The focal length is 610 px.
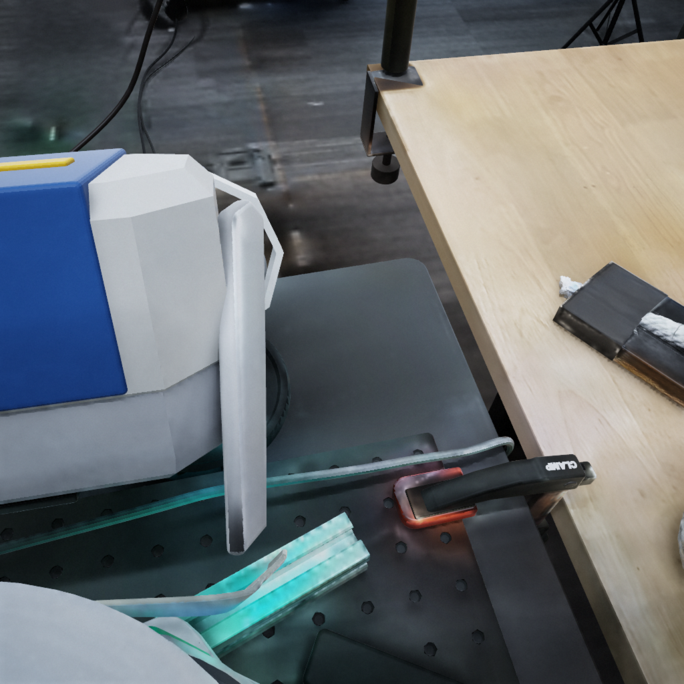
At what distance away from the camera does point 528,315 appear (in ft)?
1.494

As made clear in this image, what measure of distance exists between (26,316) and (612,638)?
0.340m

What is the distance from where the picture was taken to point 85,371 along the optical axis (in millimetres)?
185

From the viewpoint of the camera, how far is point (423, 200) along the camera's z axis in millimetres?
539

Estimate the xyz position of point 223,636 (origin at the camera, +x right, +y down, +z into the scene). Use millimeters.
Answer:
(-54, 133, 275)

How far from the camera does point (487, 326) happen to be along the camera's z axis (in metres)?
0.447

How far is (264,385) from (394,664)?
154 mm

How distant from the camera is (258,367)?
0.225m

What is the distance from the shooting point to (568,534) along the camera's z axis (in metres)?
0.371

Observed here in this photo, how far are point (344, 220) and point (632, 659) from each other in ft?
4.437

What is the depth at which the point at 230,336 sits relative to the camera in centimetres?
20.8

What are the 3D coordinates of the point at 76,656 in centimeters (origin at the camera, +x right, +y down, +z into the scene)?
(-2.9, 3.5, 6.7)

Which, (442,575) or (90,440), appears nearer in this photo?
(90,440)

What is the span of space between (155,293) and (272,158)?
1.619 metres

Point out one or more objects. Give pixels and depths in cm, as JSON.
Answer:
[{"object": "long black channel bar", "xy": [611, 310], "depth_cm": 43.6}, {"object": "grey rope", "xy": [657, 326], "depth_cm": 42.4}]

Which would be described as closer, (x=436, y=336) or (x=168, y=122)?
(x=436, y=336)

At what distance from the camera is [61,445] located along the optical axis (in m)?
0.196

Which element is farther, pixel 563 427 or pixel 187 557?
pixel 563 427
